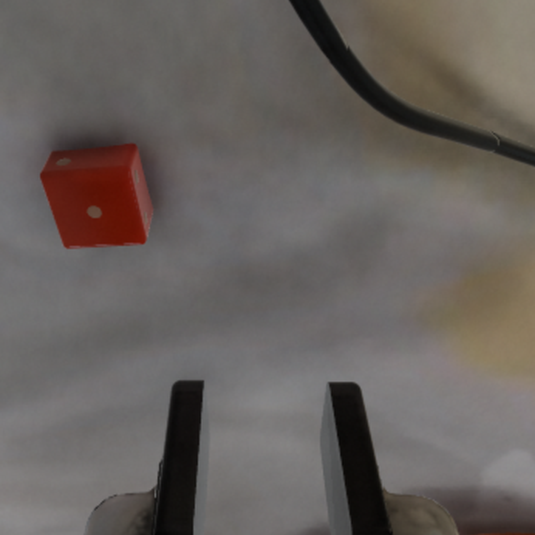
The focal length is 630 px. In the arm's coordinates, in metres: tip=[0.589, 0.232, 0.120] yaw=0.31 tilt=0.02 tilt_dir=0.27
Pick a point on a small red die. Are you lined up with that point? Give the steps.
Small red die: pixel (99, 214)
Going straight down, the gripper lands at: (261, 338)
Gap right in the image ≈ -0.030 m
Gap up in the image ≈ 0.045 m
Image right, in the arm's axes = (cos(yaw), sin(yaw)) = (cos(0.31), sin(0.31)) = (0.952, 0.305)
Image up, in the arm's axes = (-sin(yaw), cos(yaw)) = (-0.305, 0.952)
Move = gap right × image right + gap up × image up = -0.030 × (0.952, 0.305) + 0.045 × (-0.305, 0.952) = (-0.042, 0.034) m
New position = tip + move = (0.589, 0.232) + (-0.042, 0.034) = (0.547, 0.266) m
Length of the move = √((-0.042)² + 0.034²) = 0.054 m
Lined up (within 0.02 m)? 0.054 ≥ 0.02, so no
